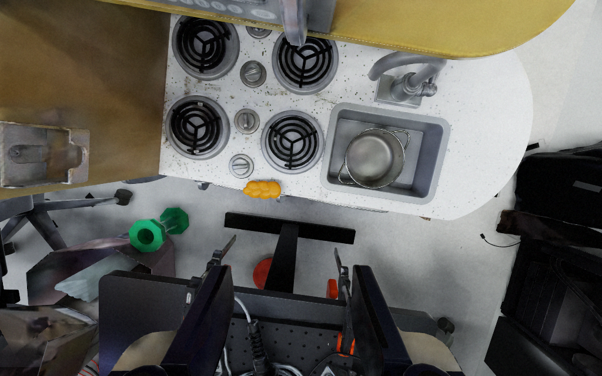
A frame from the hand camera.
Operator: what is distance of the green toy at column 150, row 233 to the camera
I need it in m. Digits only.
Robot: 0.99
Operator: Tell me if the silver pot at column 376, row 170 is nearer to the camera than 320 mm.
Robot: no
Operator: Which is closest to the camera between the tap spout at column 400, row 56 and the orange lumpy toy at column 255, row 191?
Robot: tap spout
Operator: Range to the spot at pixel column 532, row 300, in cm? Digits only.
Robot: 105
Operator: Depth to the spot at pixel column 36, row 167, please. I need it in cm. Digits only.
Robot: 28
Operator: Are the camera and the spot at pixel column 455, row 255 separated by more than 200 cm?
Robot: no
